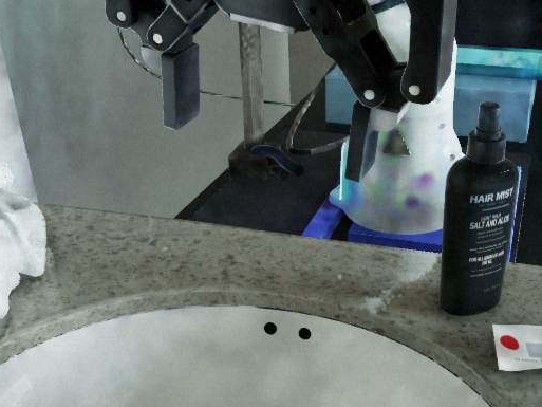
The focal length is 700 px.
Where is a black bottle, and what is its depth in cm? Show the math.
Position in the image: (464, 285)
Edges: (442, 234), (510, 238)
Apparent span = sqrt((510 - 442)^2 + (238 - 234)^2) = 68 px
Actual span: about 5.4 cm
Distance = focal length * actual span / apparent span = 700 * 5.4 / 68 = 55.6 cm
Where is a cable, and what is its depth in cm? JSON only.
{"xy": [338, 143], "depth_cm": 99.4}
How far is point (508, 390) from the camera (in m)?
0.496
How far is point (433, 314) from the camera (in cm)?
57.4
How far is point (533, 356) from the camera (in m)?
0.513
